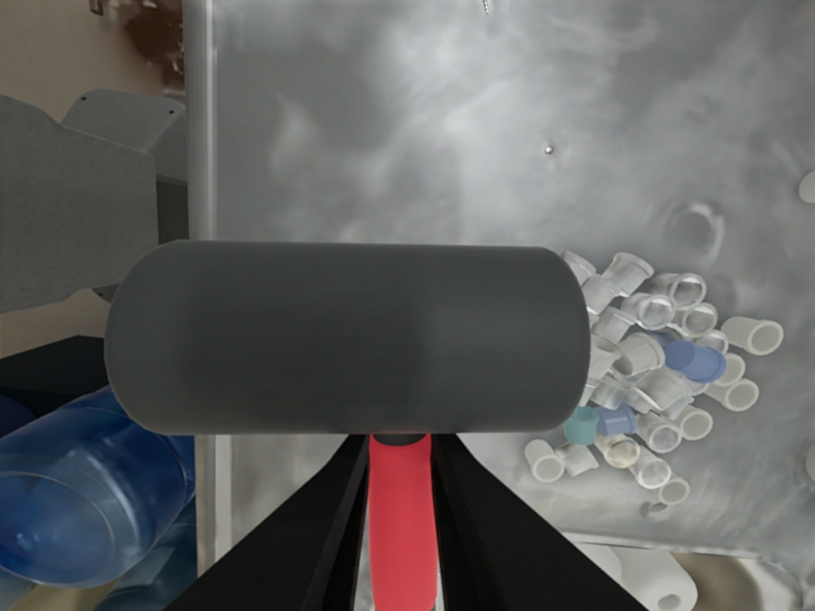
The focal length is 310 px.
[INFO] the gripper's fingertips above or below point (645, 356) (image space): Below.
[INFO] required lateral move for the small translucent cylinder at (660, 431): Right.
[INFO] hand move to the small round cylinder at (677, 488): 177 mm right, 101 mm down and 49 mm forward.
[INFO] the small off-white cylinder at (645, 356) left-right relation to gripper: Right.
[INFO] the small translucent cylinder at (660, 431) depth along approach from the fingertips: 61 mm.
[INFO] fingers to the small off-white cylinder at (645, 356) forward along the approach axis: 44 mm.
